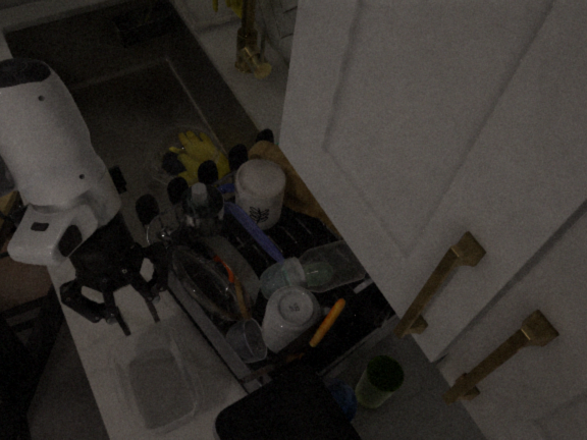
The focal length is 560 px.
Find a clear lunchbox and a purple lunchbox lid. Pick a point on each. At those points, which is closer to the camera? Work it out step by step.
Clear lunchbox: at (158, 371), depth ≈ 87.6 cm
Purple lunchbox lid: at (264, 240), depth ≈ 78.9 cm
Comparison: 78.9 < 87.6
Answer: purple lunchbox lid
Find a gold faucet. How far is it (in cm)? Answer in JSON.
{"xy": [250, 44], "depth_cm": 119.6}
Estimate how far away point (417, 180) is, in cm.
44.1
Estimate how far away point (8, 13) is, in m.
1.33
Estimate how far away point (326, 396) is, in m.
0.61
